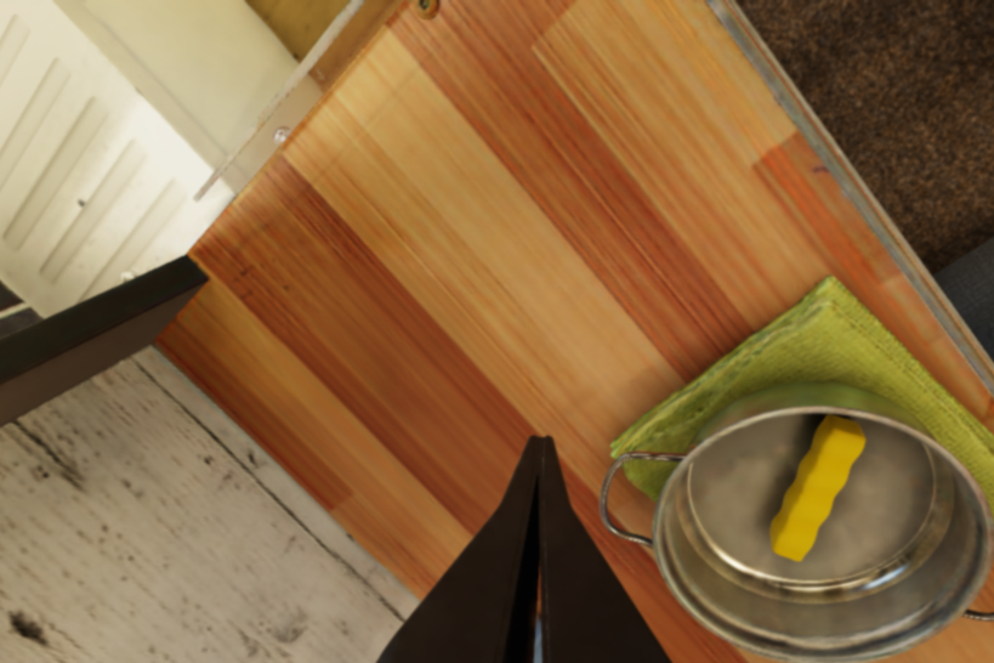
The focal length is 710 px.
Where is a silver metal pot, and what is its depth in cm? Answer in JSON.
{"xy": [926, 539], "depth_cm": 23.7}
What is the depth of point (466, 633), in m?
0.119
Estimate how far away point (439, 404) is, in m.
0.271
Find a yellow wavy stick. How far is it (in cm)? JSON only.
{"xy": [840, 442], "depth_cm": 21.5}
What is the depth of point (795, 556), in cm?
23.7
